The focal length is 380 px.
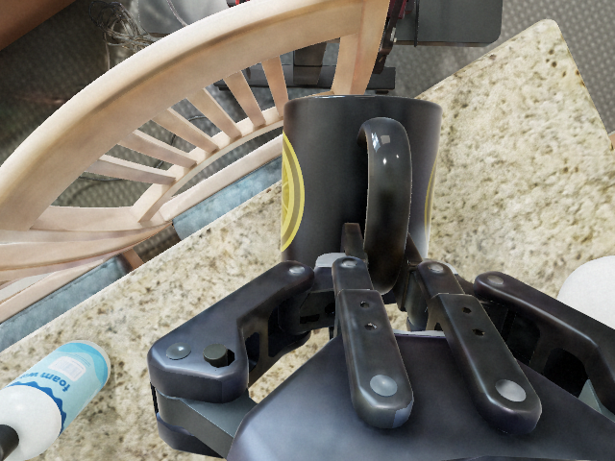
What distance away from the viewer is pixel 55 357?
39.2 centimetres

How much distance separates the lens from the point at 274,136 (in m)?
1.36

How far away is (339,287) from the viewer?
115 millimetres

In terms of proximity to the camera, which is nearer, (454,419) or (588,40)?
(454,419)

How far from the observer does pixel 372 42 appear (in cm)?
42.6

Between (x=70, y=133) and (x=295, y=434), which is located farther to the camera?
(x=70, y=133)

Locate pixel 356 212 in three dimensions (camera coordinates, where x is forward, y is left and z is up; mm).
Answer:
(175, -22, 8)

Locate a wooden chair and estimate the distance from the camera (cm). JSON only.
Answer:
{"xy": [158, 75], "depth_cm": 34.2}

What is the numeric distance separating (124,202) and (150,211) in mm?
796

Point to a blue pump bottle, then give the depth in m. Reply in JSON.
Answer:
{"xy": [42, 402], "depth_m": 0.334}

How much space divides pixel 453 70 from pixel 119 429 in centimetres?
142.1

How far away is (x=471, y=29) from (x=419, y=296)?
2.169ft

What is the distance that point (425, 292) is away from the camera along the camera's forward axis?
119 mm

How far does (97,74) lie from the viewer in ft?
4.29

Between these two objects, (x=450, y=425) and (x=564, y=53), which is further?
(x=564, y=53)

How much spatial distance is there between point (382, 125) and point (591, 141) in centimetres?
42.1

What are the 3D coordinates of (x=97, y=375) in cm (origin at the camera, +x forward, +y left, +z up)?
(41.2, 22.8, -15.7)

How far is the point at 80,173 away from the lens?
400 millimetres

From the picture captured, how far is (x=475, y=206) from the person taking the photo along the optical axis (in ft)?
1.45
